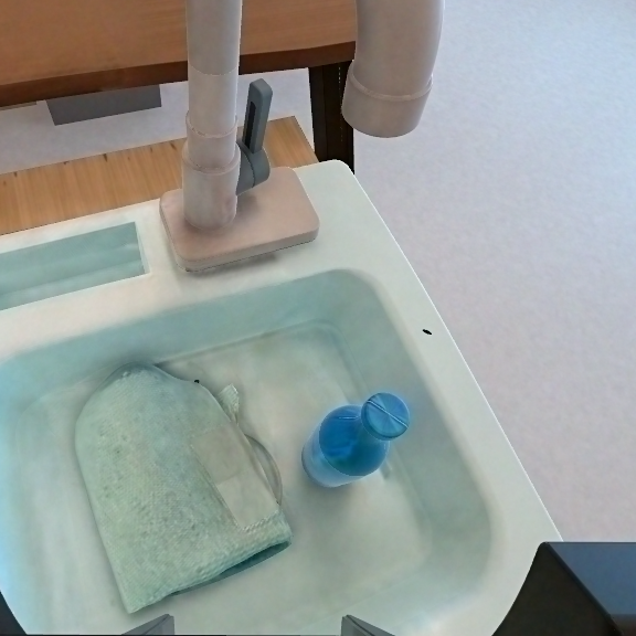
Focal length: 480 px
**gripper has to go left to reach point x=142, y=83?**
Yes

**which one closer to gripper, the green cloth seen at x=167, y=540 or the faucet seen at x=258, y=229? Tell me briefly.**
the green cloth

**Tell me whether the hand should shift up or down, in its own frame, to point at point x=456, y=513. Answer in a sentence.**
For pointing at point x=456, y=513, the required vertical shift in the gripper's frame is down.

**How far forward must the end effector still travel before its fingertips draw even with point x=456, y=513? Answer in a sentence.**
It's 8.7 cm.

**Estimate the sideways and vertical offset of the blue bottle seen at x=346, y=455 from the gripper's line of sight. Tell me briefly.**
3.8 cm right and 1.2 cm up, then it's aligned.

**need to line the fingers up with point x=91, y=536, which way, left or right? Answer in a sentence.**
It's left for point x=91, y=536.

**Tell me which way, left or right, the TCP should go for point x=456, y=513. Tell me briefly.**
Should be right.

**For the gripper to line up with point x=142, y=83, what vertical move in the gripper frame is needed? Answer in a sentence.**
Shift 18.2 cm up to line up.

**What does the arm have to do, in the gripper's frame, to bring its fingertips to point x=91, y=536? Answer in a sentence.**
The fingertips will meet point x=91, y=536 after a gripper-frame move of 8.5 cm left, 4.9 cm down and 9.2 cm forward.

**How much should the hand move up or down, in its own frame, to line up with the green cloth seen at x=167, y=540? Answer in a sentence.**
The gripper's vertical error to the green cloth seen at x=167, y=540, expressed in its own frame, is 4.5 cm down.

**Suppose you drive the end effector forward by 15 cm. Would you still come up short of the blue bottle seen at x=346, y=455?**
No

